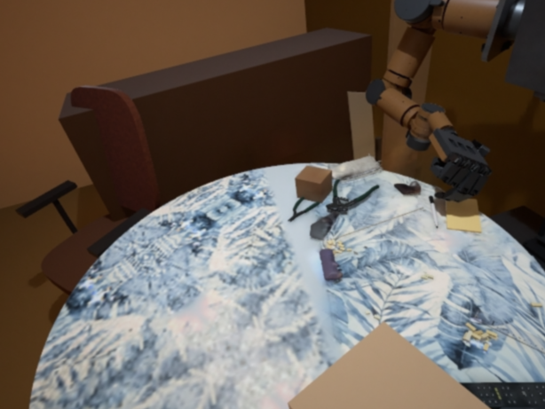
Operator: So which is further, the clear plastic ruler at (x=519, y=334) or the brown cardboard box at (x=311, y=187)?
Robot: The brown cardboard box is further away.
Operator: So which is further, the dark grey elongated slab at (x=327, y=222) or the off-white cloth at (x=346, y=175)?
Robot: The off-white cloth is further away.
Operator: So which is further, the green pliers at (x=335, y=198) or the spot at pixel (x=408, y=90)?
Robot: The spot at pixel (x=408, y=90) is further away.
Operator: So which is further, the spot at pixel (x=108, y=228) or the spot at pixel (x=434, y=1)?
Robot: The spot at pixel (x=108, y=228) is further away.
